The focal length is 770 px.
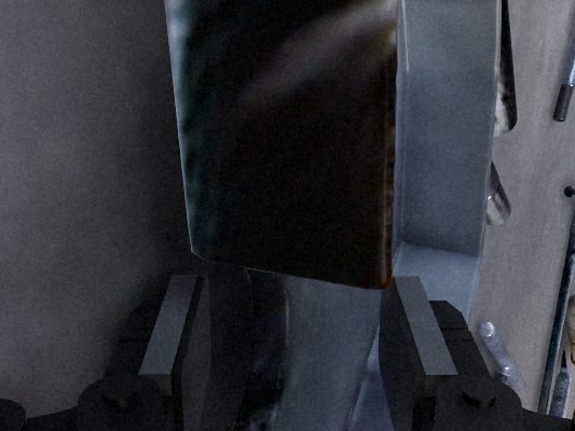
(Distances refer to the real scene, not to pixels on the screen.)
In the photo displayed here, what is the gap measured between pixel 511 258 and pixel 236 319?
1.003 ft

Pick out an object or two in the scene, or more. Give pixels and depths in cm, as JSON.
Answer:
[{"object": "long thin metal rod", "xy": [553, 347], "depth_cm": 64.0}]

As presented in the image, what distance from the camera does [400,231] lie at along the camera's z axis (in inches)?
9.57

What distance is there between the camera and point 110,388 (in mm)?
111

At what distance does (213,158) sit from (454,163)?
127mm

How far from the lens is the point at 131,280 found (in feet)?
0.48

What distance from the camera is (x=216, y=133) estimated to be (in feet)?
0.38

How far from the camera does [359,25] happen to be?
0.10 metres

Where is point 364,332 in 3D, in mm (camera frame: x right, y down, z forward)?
(22, 33, 218)

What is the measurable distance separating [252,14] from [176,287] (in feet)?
0.20

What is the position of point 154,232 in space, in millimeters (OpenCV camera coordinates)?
(-26, 3, 150)

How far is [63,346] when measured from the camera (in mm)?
133

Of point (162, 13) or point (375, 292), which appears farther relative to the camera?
point (375, 292)

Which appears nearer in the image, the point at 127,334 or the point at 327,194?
the point at 327,194

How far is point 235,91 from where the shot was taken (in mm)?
112

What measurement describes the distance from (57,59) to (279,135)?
0.126 ft

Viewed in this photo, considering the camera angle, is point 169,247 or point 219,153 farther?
point 169,247

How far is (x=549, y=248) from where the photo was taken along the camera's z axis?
566mm
